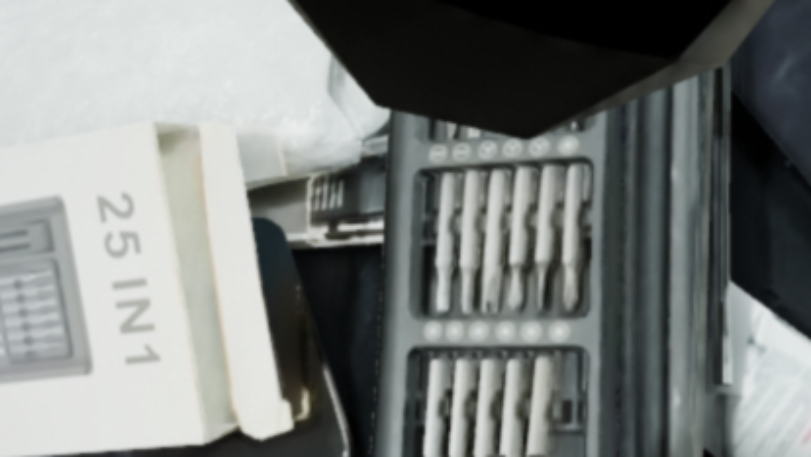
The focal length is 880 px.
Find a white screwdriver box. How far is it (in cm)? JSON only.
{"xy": [55, 299], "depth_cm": 19.5}
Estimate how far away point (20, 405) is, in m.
0.20
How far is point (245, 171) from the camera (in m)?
0.21
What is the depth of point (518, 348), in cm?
16.4
